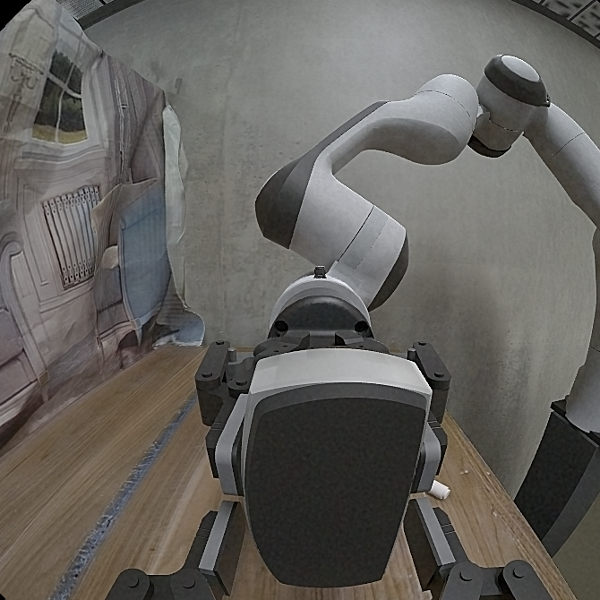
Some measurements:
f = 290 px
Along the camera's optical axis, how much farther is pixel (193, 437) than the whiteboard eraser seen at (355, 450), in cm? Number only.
33.0
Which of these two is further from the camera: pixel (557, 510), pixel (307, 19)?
pixel (307, 19)
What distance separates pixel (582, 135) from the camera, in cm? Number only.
25.8
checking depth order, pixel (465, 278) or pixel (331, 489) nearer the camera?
pixel (331, 489)
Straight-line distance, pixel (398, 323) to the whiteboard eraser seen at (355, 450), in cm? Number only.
78.4
